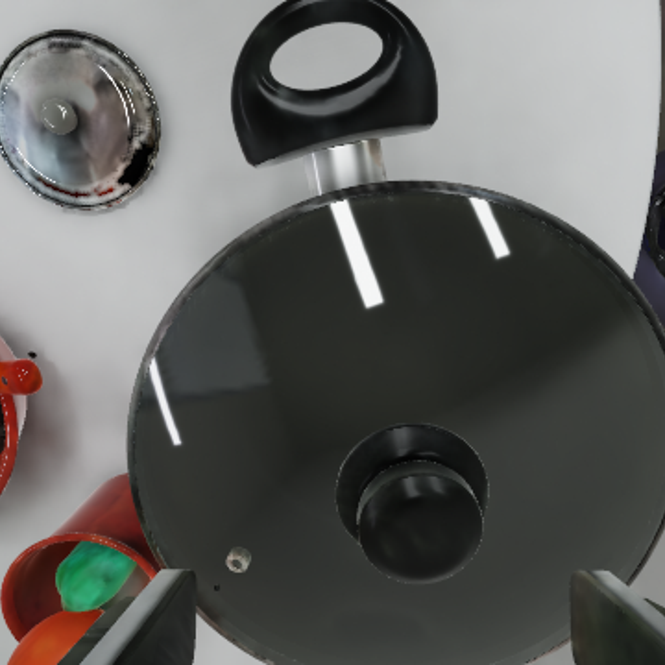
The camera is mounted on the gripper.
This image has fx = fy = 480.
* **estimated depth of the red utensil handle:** 221 mm
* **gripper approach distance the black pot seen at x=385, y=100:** 67 mm
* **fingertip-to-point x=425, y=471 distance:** 59 mm
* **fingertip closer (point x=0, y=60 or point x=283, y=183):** point x=283, y=183
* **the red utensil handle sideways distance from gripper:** left by 154 mm
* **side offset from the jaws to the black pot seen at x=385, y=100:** right by 7 mm
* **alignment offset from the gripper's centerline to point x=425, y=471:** right by 19 mm, then up by 13 mm
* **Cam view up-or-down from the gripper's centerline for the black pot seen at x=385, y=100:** up
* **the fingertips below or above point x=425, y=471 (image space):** below
